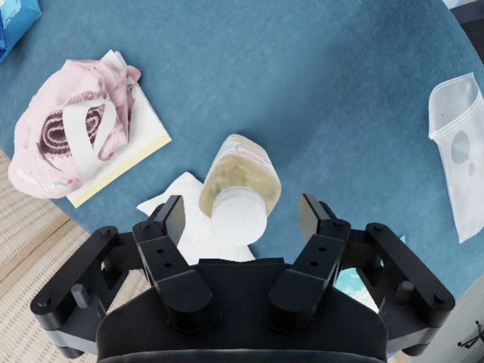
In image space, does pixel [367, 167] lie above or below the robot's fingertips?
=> In the picture, pixel [367, 167] is above the robot's fingertips.
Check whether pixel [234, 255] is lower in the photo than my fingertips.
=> Yes.
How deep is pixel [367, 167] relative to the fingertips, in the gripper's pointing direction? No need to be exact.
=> About 18 cm.
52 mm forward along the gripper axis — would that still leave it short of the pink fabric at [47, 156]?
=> yes
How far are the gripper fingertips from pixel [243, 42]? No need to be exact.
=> approx 23 cm
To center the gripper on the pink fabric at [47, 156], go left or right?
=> From what I can see, left.
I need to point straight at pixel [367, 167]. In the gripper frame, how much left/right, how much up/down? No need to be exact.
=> The gripper should go 18 cm to the right and 2 cm down.
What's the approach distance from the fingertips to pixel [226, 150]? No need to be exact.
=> 7 cm more.
